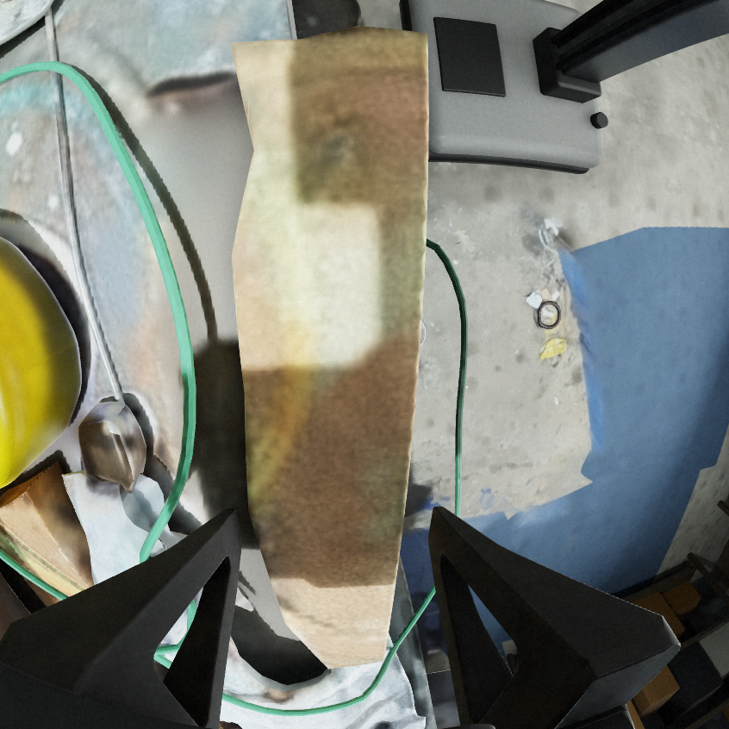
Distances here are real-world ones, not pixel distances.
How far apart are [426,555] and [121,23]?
155.8cm

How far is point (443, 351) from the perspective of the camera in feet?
3.61

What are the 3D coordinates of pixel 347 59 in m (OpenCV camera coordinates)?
(-0.003, -0.066, 0.068)

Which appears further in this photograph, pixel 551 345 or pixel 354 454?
pixel 551 345

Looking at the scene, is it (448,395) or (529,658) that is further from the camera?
(448,395)

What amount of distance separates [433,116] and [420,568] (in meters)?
1.47

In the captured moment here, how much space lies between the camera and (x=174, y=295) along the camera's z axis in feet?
0.27

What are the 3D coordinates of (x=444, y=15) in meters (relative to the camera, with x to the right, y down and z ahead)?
(0.186, -0.791, 0.636)

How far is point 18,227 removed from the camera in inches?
3.28

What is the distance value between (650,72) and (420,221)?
5.107 ft

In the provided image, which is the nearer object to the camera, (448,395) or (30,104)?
(30,104)

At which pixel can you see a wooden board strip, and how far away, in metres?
(317, 514), 0.103 metres

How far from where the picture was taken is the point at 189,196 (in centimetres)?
8.8

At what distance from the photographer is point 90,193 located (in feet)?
0.28

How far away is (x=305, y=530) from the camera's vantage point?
4.10 inches

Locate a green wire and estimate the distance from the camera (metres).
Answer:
(146, 551), 0.095 metres

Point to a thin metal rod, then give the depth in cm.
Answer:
(67,192), 8.1 cm

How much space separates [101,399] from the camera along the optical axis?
10.4 centimetres

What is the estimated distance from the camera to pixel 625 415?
48.49 inches

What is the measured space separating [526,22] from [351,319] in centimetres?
106.1
